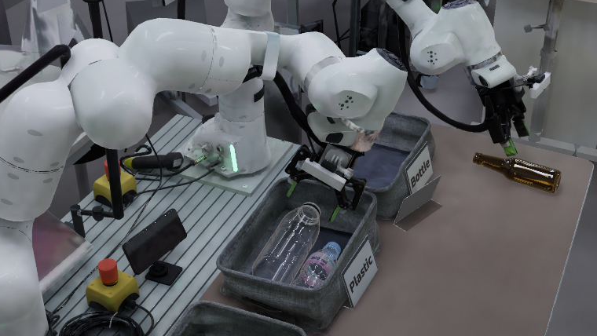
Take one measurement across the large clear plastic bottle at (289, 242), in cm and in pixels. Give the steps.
True span ≈ 7.5 cm
Opposite edges: (273, 233), (307, 253)
Apparent span = √((307 - 273)² + (253 - 233)²) = 39 px
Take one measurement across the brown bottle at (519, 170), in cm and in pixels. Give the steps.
True span ≈ 19.3 cm
Opposite edges: (473, 156), (560, 183)
Apparent span = √((560 - 473)² + (183 - 156)²) = 91 px
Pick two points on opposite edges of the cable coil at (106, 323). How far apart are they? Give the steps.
True span ≈ 14.0 cm
Opposite edges: (65, 323), (137, 323)
Apparent span = 137 - 65 = 72 px
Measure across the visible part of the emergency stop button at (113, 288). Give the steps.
True span ≈ 9.6 cm
Opposite edges: (94, 279), (136, 299)
Apparent span = √((136 - 94)² + (299 - 279)²) = 47 px
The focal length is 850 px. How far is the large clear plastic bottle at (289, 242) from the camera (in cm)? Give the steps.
Depth = focal length · true span / apparent span = 850 · 7.5 / 39 = 163.5 cm
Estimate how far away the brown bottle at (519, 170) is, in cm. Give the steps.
Depth = focal length · true span / apparent span = 850 · 19.3 / 91 = 180.3 cm
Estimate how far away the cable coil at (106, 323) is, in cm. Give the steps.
Depth = focal length · true span / apparent span = 850 · 14.0 / 72 = 165.3 cm
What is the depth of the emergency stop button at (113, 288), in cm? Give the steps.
Depth = focal length · true span / apparent span = 850 · 9.6 / 47 = 173.6 cm
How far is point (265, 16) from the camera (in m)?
1.970
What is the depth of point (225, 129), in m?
2.081
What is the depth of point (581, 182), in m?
1.887
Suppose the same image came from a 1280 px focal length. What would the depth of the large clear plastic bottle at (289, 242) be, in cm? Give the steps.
Depth = focal length · true span / apparent span = 1280 · 7.5 / 39 = 246.2 cm
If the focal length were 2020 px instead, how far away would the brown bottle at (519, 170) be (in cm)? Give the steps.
Depth = focal length · true span / apparent span = 2020 · 19.3 / 91 = 428.4 cm
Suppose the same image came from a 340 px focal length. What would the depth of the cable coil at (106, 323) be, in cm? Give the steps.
Depth = focal length · true span / apparent span = 340 · 14.0 / 72 = 66.1 cm
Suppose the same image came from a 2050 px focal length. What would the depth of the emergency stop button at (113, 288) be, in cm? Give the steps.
Depth = focal length · true span / apparent span = 2050 · 9.6 / 47 = 418.7 cm
